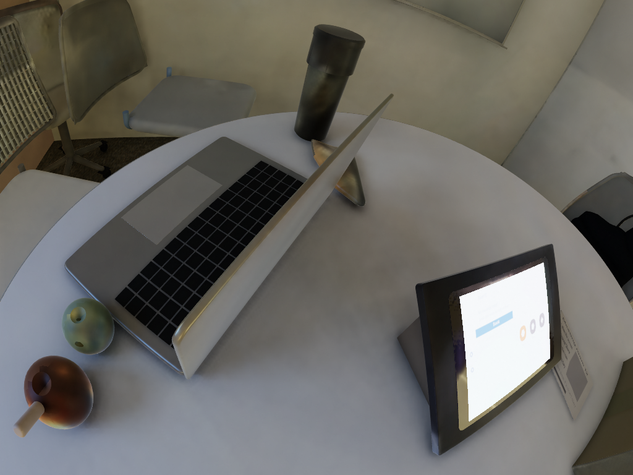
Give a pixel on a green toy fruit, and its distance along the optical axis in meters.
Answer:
(90,329), 0.235 meters

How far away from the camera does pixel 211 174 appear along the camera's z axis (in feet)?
1.475

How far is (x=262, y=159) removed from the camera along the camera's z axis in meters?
0.498

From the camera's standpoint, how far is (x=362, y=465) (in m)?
0.266

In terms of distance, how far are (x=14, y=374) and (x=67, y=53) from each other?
3.211ft

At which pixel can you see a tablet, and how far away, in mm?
(498,359), 321 mm

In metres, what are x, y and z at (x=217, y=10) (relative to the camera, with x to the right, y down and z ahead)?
(-0.439, -1.009, 1.115)

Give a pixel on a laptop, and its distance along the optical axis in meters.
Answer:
(225, 210), 0.412 meters

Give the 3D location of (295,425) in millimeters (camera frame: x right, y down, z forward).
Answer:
(-21, 189, 280)

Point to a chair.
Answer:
[97,39]

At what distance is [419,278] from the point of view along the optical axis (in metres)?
0.442

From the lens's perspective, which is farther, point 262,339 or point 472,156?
point 472,156

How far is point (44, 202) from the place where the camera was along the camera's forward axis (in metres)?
0.628

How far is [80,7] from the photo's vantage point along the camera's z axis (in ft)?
2.202

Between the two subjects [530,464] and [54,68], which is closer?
[530,464]

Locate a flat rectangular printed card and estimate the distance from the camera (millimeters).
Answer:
[572, 378], 384 millimeters

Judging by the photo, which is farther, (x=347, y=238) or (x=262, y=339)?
(x=347, y=238)

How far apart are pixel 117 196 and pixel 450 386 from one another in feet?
1.615

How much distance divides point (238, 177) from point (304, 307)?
0.219 meters

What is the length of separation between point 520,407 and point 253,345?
37.9 cm

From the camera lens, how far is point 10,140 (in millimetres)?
660

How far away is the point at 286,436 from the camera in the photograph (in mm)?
271
